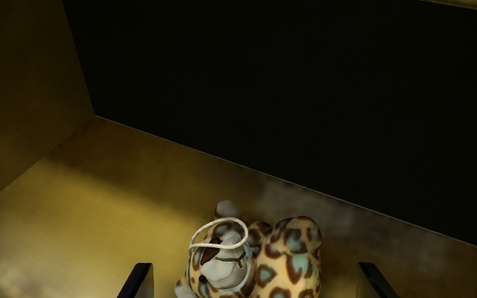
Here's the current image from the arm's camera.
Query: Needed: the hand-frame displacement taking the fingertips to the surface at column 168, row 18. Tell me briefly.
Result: Move 41 millimetres to the left, 112 millimetres up and 57 millimetres forward.
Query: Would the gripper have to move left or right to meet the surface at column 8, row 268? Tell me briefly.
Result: left
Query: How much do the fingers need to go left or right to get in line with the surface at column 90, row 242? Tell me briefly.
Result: About 81 millimetres to the left.
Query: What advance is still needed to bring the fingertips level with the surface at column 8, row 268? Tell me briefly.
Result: 31 millimetres along the approach axis.
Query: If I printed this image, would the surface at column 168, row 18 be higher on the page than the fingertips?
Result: Yes.
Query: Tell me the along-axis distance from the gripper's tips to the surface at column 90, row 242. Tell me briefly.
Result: 43 millimetres more.
